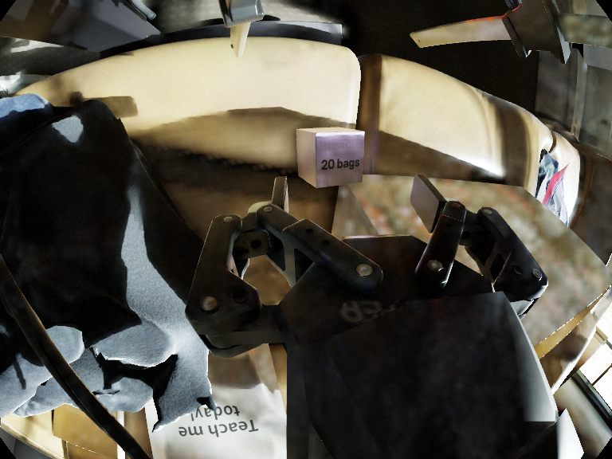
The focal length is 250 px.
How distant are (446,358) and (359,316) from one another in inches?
1.48

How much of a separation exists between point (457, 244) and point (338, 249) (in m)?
0.048

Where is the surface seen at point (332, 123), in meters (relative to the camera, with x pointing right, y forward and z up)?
(0.031, 0.277, 0.123)

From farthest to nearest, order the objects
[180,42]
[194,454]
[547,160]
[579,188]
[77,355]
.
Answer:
[579,188]
[547,160]
[194,454]
[180,42]
[77,355]

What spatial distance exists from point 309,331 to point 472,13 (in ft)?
4.125

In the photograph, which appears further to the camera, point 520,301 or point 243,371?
point 243,371

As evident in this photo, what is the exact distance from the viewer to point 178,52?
7.90 inches

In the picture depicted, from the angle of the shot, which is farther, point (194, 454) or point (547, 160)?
point (547, 160)

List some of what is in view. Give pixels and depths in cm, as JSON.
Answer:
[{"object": "plastic bag", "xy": [556, 192], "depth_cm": 35.3}, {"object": "small pink box", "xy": [332, 166], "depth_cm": 24.1}]

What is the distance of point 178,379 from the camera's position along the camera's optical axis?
11.7 cm

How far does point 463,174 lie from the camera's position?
346mm

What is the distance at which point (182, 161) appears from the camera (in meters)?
0.242

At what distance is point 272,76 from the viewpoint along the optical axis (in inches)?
9.27

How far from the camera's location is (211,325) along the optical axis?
69 millimetres

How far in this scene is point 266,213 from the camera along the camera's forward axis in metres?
0.113

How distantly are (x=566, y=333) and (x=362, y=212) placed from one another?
1.458ft

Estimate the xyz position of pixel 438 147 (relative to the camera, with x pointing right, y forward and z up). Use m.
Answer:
(0.187, 0.313, 0.115)

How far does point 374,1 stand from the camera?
55.5cm
